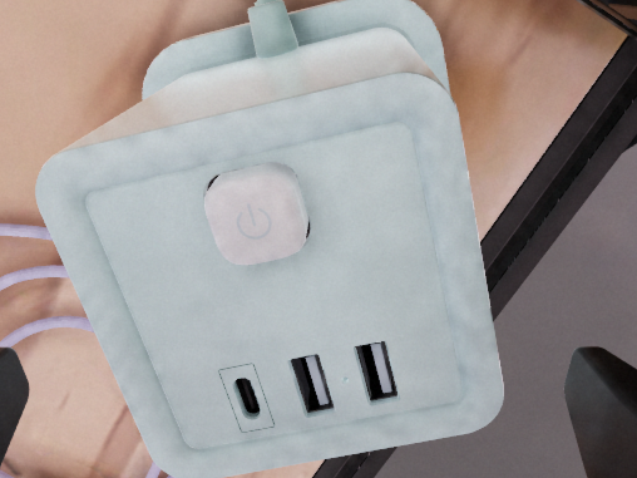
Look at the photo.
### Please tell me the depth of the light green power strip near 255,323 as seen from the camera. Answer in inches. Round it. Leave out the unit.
4

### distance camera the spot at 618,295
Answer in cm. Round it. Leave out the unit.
113

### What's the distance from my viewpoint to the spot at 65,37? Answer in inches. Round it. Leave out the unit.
7

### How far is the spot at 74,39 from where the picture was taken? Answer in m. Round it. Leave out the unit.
0.17

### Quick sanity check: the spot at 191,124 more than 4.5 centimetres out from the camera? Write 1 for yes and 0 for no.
1

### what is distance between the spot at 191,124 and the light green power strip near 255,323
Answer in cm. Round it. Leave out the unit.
3

